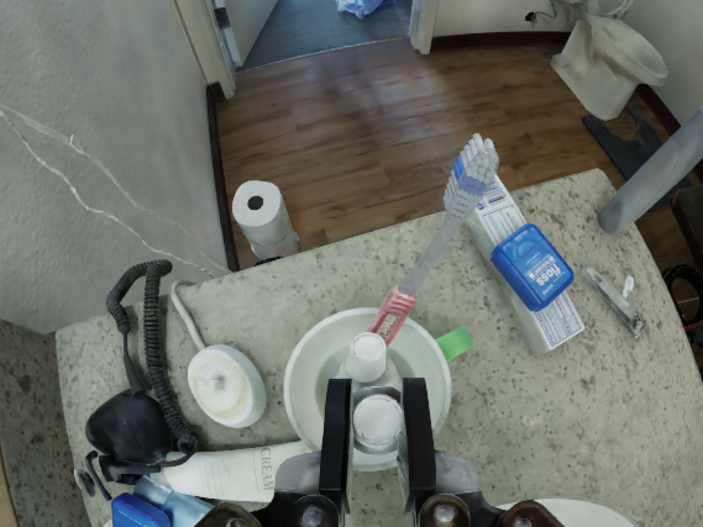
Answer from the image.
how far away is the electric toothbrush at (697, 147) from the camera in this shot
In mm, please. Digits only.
154
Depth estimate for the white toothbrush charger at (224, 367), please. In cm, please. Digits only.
22.3
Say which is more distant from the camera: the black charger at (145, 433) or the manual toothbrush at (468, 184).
black charger
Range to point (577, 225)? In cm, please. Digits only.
27.9
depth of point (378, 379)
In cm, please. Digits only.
15.9
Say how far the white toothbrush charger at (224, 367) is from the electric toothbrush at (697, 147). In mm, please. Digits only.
345
